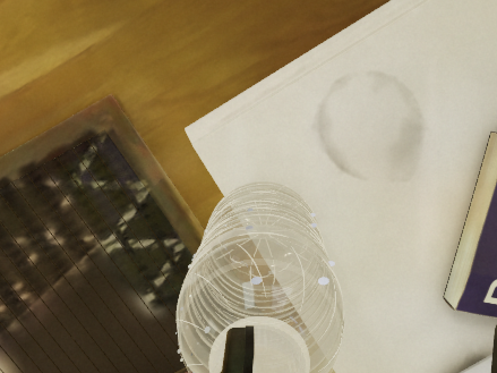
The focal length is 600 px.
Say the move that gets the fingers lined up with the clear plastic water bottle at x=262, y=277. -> left: 3.0 cm, then up: 1.1 cm
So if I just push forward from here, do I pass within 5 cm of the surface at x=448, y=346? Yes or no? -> no
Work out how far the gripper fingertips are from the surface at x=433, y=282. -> 21.7 cm
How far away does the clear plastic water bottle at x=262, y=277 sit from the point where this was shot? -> 19.7 cm
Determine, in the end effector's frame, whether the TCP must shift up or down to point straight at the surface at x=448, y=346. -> down
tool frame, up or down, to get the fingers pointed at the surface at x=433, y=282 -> down
